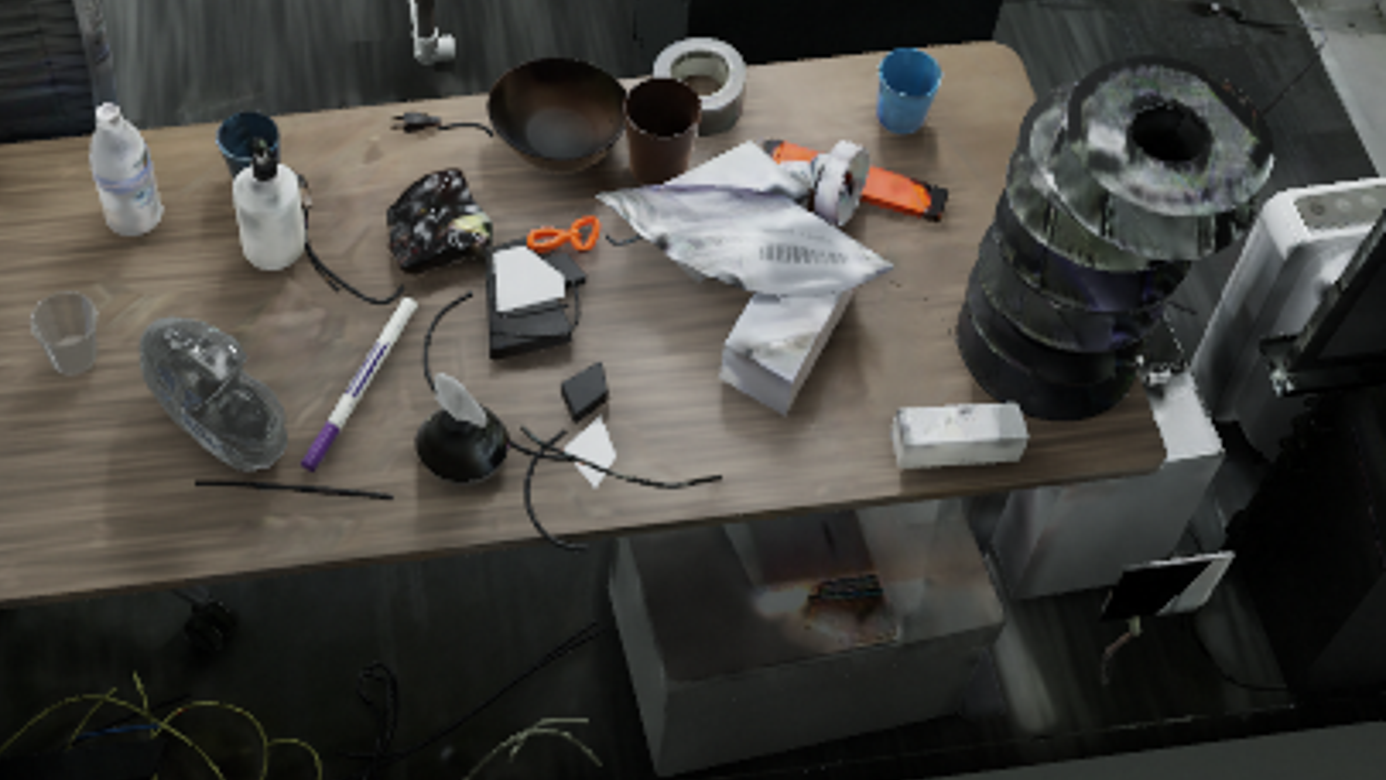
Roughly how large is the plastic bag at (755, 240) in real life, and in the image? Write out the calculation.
Actual size ≈ 31.1 cm
Endpoints: (609, 191), (872, 279)
Size in the image = √((872 − 609)² + (279 − 191)²) = 277 px
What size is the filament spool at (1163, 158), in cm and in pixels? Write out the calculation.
Actual size ≈ 18.9 cm
Endpoints: (1064, 126), (1258, 190)
Size in the image = √((1258 − 1064)² + (190 − 126)²) = 204 px
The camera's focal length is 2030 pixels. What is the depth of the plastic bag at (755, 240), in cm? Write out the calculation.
Distance = focal length × actual size / size in the image = 2030 × 31.1 / 277 = 227.9 cm
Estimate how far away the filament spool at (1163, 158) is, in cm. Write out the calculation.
Distance = focal length × actual size / size in the image = 2030 × 18.9 / 204 = 188.1 cm
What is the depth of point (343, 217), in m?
2.421
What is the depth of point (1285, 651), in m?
2.802
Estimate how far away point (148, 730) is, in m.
2.773
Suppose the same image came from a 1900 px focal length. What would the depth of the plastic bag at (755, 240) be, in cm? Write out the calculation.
Distance = focal length × actual size / size in the image = 1900 × 31.1 / 277 = 213.3 cm
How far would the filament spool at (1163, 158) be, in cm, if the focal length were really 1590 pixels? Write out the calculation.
Distance = focal length × actual size / size in the image = 1590 × 18.9 / 204 = 147.3 cm
